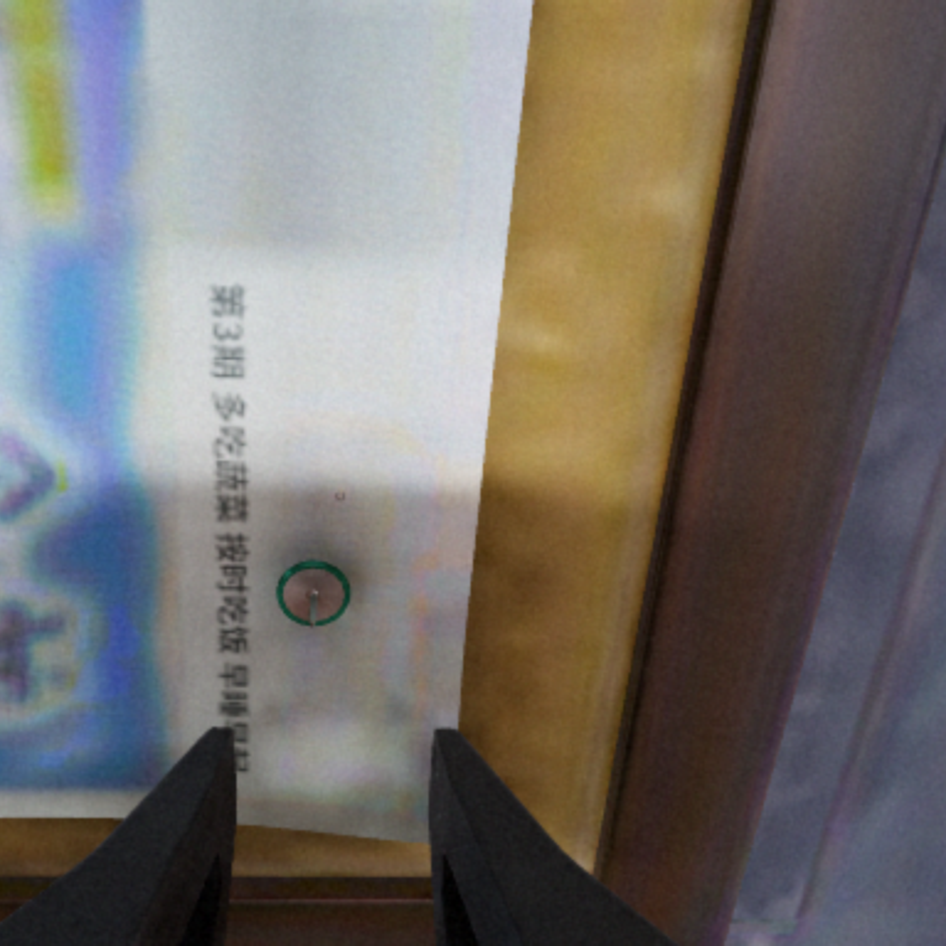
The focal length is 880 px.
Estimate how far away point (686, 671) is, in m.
0.137
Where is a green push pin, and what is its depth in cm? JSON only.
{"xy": [314, 582], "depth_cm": 13.0}
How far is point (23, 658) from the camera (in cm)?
13.6
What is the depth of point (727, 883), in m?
0.155
